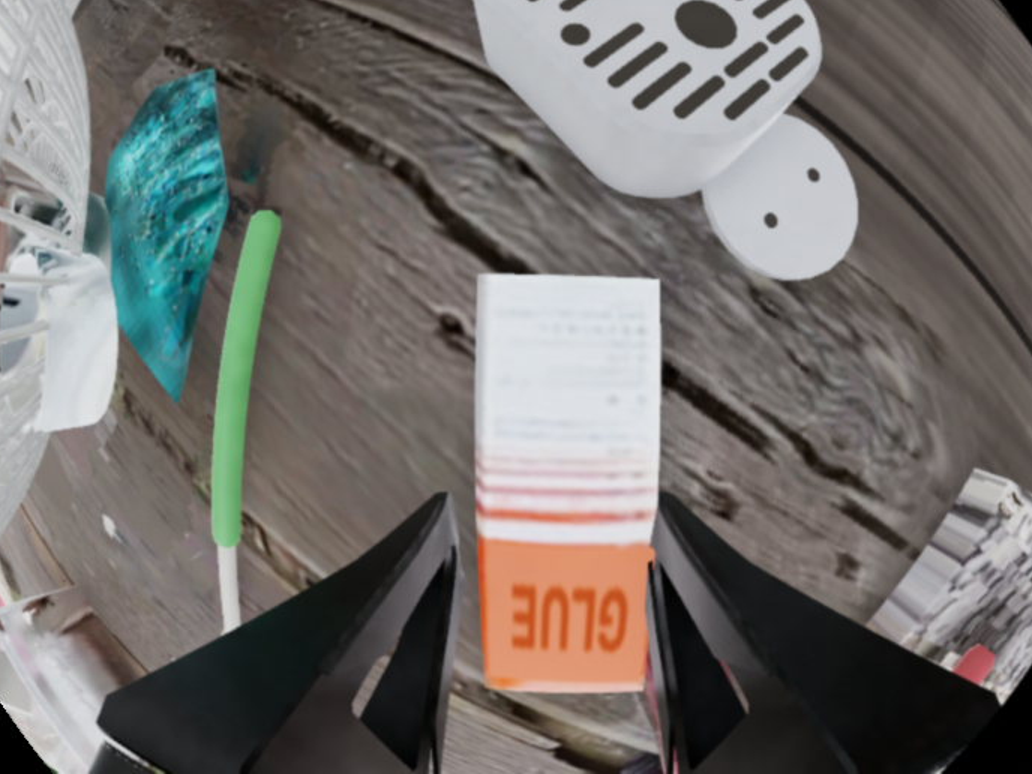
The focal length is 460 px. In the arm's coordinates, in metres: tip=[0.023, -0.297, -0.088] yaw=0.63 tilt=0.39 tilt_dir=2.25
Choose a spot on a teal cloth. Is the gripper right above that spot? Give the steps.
Teal cloth: at (183, 195)
Spot straight below the gripper: (550, 501)
Error right in the picture ≈ -0.112 m
Error up in the picture ≈ 0.084 m
Picture right, in the arm's axes = (cos(yaw), sin(yaw)) = (cos(0.63), sin(0.63)) = (0.808, 0.589)
Picture up, in the arm's axes = (-sin(yaw), cos(yaw)) = (-0.589, 0.808)
Move = error right × picture right + error up × picture up = -0.112 × (0.808, 0.589) + 0.084 × (-0.589, 0.808) = (-0.140, 0.002) m
Goal = tip + move = (0.023, -0.297) + (-0.140, 0.002) = (-0.117, -0.295) m
Distance to move = √((-0.140)² + 0.002²) = 0.140 m
Lined up (within 0.02 m)? 0.140 ≥ 0.02, so no
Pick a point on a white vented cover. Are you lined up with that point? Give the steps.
White vented cover: at (602, 57)
Spot straight below the gripper: (550, 501)
Error right in the picture ≈ 0.010 m
Error up in the picture ≈ 0.095 m
Picture right, in the arm's axes = (cos(yaw), sin(yaw)) = (cos(0.63), sin(0.63)) = (0.808, 0.589)
Picture up, in the arm's axes = (-sin(yaw), cos(yaw)) = (-0.589, 0.808)
Move = error right × picture right + error up × picture up = 0.010 × (0.808, 0.589) + 0.095 × (-0.589, 0.808) = (-0.048, 0.083) m
Goal = tip + move = (0.023, -0.297) + (-0.048, 0.083) = (-0.025, -0.214) m
Distance to move = √((-0.048)² + 0.083²) = 0.096 m
Lined up (within 0.02 m)? 0.096 ≥ 0.02, so no
